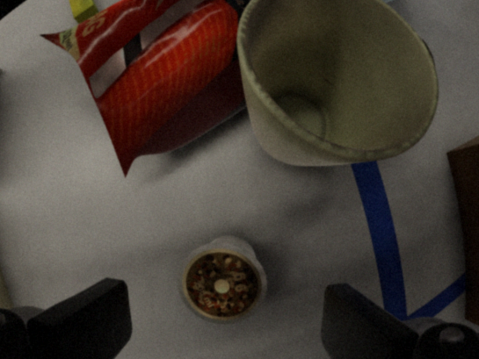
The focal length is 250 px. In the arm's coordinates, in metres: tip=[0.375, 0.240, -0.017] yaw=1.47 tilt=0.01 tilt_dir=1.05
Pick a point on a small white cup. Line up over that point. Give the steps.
Small white cup: pixel (207, 274)
Spot straight below the gripper: (229, 269)
Gap right in the picture: about -0.011 m
Gap up in the picture: about -0.002 m
Picture right, in the arm's axes = (cos(yaw), sin(yaw)) = (cos(1.47), sin(1.47)) = (0.101, 0.995)
Picture up, in the arm's axes = (-sin(yaw), cos(yaw)) = (-0.995, 0.101)
Move = gap right * picture right + gap up * picture up = -0.011 * (0.101, 0.995) + (-0.002) * (-0.995, 0.101) = (0.001, -0.011) m
Goal = tip + move = (0.375, 0.240) + (0.001, -0.011) = (0.376, 0.229) m
Length of the move = sqrt(0.001^2 + (-0.011)^2) = 0.011 m
Lined up before moving (within 0.02 m)? 0.011 < 0.02, so yes
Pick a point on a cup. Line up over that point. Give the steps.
Cup: pixel (337, 52)
Spot straight below the gripper: (229, 269)
Gap right in the picture: about 0.062 m
Gap up in the picture: about 0.119 m
Picture right, in the arm's axes = (cos(yaw), sin(yaw)) = (cos(1.47), sin(1.47)) = (0.101, 0.995)
Picture up, in the arm's axes = (-sin(yaw), cos(yaw)) = (-0.995, 0.101)
Move = gap right * picture right + gap up * picture up = 0.062 * (0.101, 0.995) + 0.119 * (-0.995, 0.101) = (-0.112, 0.074) m
Goal = tip + move = (0.375, 0.240) + (-0.112, 0.074) = (0.263, 0.314) m
Length of the move = sqrt((-0.112)^2 + 0.074^2) = 0.134 m
Lined up before moving (within 0.02 m)? 0.134 >= 0.02, so no
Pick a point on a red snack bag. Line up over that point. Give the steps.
Red snack bag: pixel (146, 70)
Spot straight below the gripper: (229, 269)
Gap right in the picture: about -0.041 m
Gap up in the picture: about 0.098 m
Picture right, in the arm's axes = (cos(yaw), sin(yaw)) = (cos(1.47), sin(1.47)) = (0.101, 0.995)
Picture up, in the arm's axes = (-sin(yaw), cos(yaw)) = (-0.995, 0.101)
Move = gap right * picture right + gap up * picture up = -0.041 * (0.101, 0.995) + 0.098 * (-0.995, 0.101) = (-0.102, -0.031) m
Goal = tip + move = (0.375, 0.240) + (-0.102, -0.031) = (0.273, 0.209) m
Length of the move = sqrt((-0.102)^2 + (-0.031)^2) = 0.107 m
Lined up before moving (within 0.02 m)? 0.107 >= 0.02, so no
